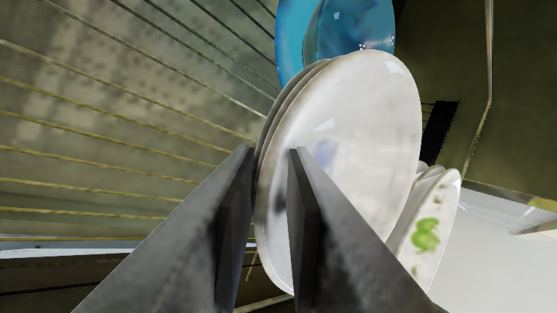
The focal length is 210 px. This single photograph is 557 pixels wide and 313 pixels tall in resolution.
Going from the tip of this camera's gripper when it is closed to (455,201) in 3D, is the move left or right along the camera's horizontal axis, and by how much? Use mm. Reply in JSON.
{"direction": "right", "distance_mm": 209}

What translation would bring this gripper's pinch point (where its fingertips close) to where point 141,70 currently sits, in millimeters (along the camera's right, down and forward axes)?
(-135, -96, 117)

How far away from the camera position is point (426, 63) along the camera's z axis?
578 millimetres

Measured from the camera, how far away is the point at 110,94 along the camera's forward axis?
20.0cm

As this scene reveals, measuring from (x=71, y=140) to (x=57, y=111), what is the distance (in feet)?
0.086

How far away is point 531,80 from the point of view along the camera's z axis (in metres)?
0.425

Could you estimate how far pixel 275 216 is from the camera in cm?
8.0

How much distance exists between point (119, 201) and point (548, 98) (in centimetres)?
73.3

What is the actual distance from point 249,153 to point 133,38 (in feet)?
0.687

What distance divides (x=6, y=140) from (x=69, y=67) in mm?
96

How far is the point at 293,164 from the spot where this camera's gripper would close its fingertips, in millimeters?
27

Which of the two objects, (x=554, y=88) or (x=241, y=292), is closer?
(x=241, y=292)

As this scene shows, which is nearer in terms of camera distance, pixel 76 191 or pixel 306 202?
pixel 306 202

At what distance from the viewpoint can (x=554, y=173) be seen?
1.230ft

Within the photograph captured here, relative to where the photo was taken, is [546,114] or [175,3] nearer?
[175,3]

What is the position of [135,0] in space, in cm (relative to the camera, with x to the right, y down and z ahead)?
(-13.4, -14.6, 19.5)

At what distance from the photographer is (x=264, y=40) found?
11.38 inches

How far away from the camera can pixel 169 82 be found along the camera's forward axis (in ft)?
0.749

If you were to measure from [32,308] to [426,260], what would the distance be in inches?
15.63

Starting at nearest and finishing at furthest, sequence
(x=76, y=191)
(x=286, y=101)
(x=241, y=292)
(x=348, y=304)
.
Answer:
(x=348, y=304) → (x=286, y=101) → (x=76, y=191) → (x=241, y=292)

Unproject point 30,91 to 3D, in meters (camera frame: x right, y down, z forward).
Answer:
(-0.199, -0.052, 0.168)

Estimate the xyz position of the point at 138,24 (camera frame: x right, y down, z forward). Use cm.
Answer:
(-13.5, -12.7, 20.0)

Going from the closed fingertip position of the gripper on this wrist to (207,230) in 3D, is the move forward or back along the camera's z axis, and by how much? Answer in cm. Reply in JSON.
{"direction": "back", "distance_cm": 5.8}

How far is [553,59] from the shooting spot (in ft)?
1.352

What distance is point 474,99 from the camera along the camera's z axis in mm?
482

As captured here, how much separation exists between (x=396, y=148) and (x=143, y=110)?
0.236 meters

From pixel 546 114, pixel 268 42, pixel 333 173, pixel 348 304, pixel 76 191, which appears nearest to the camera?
pixel 348 304
